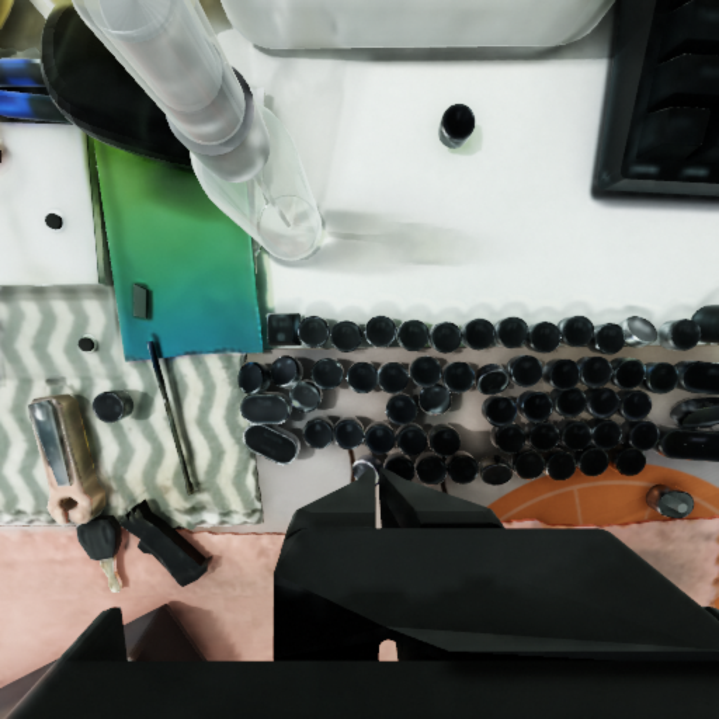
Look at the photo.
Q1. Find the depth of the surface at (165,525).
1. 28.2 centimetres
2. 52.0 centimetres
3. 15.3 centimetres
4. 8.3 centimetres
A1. 3

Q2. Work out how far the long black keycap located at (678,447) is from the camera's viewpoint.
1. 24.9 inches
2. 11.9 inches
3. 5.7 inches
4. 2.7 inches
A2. 3

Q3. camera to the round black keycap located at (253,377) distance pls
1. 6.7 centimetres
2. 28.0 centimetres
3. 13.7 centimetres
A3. 3

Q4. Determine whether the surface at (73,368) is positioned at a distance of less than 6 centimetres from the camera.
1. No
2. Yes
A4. 1

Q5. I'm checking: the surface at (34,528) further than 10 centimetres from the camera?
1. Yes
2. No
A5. 1

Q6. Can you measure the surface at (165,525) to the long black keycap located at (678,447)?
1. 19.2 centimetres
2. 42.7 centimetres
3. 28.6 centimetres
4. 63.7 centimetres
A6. 3

